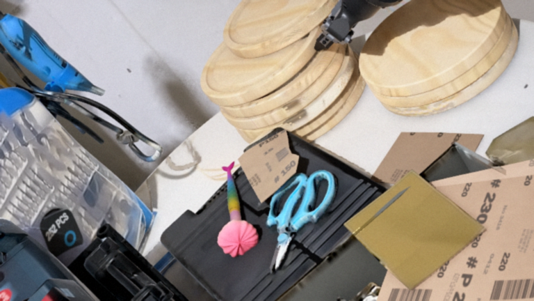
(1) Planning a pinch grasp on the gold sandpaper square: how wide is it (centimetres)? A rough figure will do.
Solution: 9
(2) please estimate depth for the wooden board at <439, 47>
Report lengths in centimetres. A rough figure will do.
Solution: 112
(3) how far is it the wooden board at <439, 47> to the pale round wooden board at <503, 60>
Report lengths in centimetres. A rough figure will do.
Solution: 8
